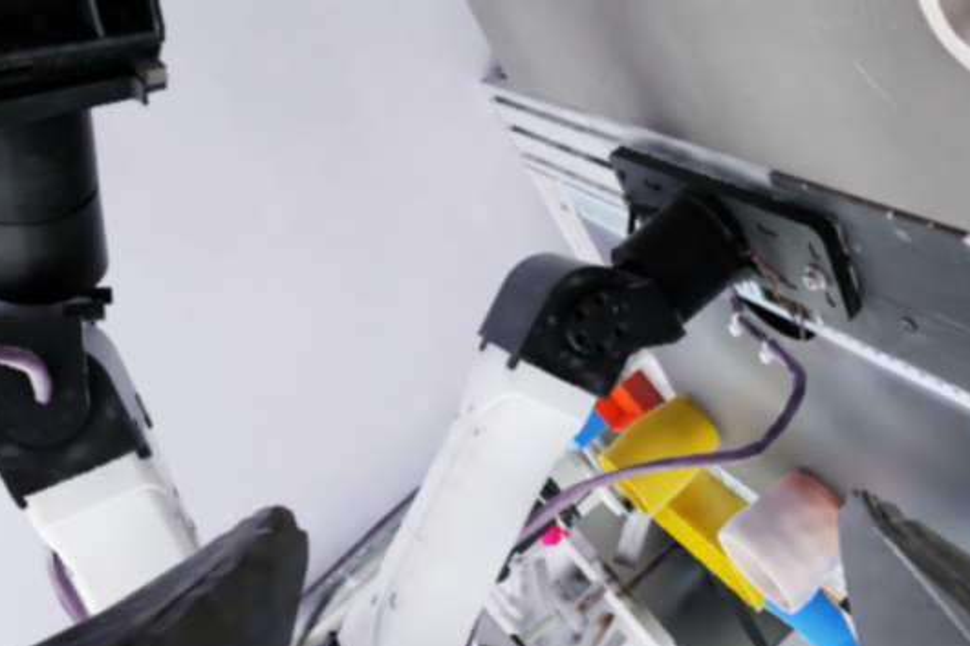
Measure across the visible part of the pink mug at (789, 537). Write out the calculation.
Physical size ≈ 8.4 cm
Endpoints: (754, 501), (828, 576)
Apparent size = sqrt((828 - 754)^2 + (576 - 501)^2) = 105 px
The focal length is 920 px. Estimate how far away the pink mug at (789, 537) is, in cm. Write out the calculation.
Depth = focal length * physical size / apparent size = 920 * 8.4 / 105 = 73.6 cm
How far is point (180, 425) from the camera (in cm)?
76.4
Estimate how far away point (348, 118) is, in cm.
74.3
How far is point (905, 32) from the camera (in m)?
0.35
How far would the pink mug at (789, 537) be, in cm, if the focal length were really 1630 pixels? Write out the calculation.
Depth = focal length * physical size / apparent size = 1630 * 8.4 / 105 = 130.4 cm
